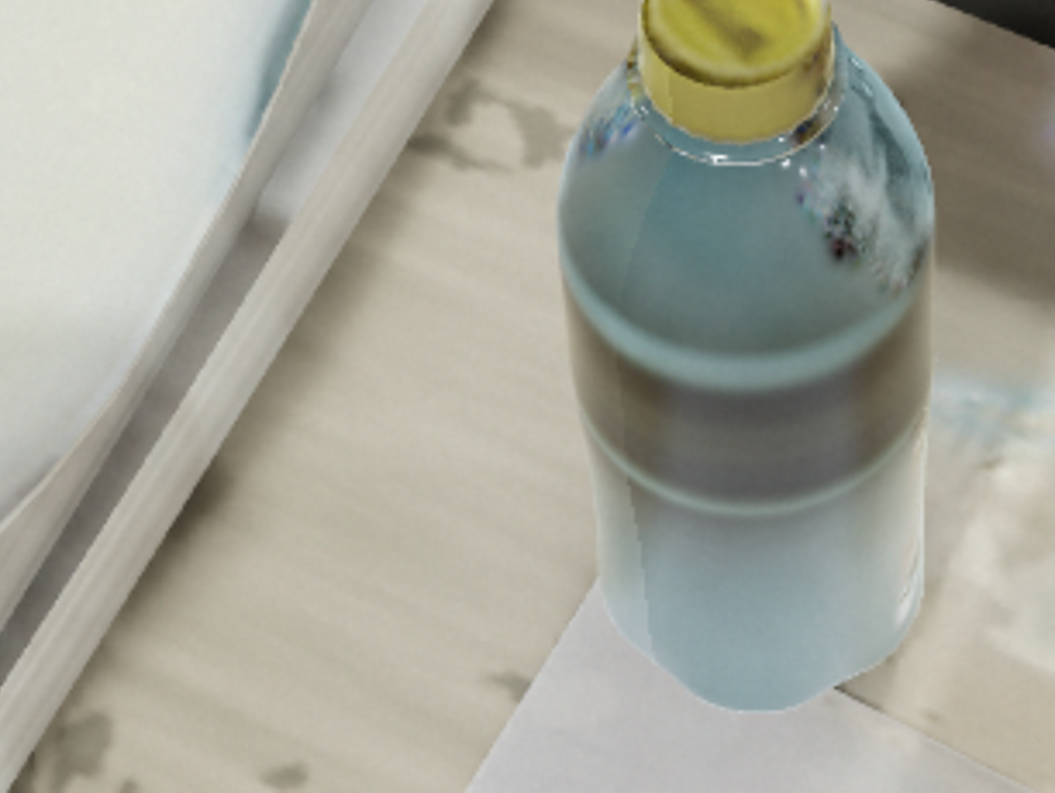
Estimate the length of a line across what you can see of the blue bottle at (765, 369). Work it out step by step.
Actual span: about 5.7 cm
Endpoints: (572, 383), (934, 358)
Span in the image = sqrt((934 - 572)^2 + (383 - 358)^2) = 363 px
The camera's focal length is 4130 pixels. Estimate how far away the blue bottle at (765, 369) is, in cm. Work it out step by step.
Depth = focal length * actual span / span in the image = 4130 * 5.7 / 363 = 64.9 cm
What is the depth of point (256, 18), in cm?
69.2
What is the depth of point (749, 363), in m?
0.616
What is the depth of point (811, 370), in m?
0.619
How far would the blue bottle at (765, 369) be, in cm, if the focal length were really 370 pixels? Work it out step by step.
Depth = focal length * actual span / span in the image = 370 * 5.7 / 363 = 5.8 cm
